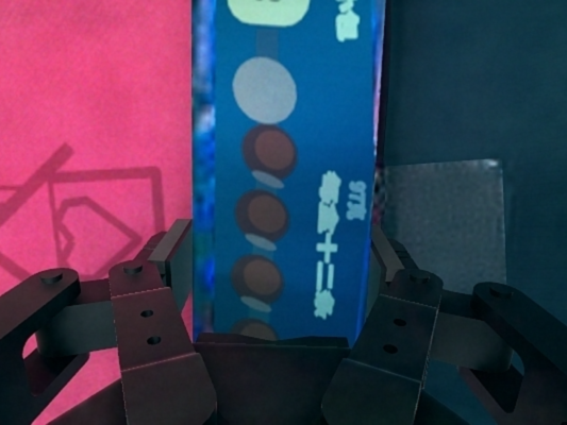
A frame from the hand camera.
Query: Pixel column 252, row 114: less than 0.22 m from camera?
Result: yes
Query: Pixel column 206, row 203 — depth, in m? No need to be exact. Reply in plain English.
Result: Pixel column 206, row 203 sits about 0.11 m away.
Query: Pixel column 433, row 368 or pixel column 519, row 396, which one's closer? Reply in plain English.
Result: That's pixel column 519, row 396.
Query: What distance is pixel column 224, row 138 from the camera at, in m? No need to be exact. Reply in plain English.
Result: It's 0.11 m away.
Query: Estimate the true distance between pixel column 224, row 138 and pixel column 433, row 368. I need it in m. No need to be exact. Reply in plain English.
Result: Close to 0.13 m.
